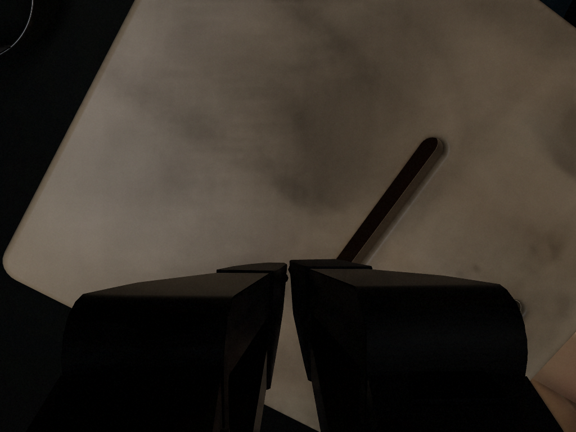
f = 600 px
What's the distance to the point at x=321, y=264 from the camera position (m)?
About 0.124 m
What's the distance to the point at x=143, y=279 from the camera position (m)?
About 0.186 m
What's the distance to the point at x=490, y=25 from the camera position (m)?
About 0.161 m
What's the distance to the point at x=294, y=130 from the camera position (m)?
About 0.170 m
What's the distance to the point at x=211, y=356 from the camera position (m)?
About 0.071 m
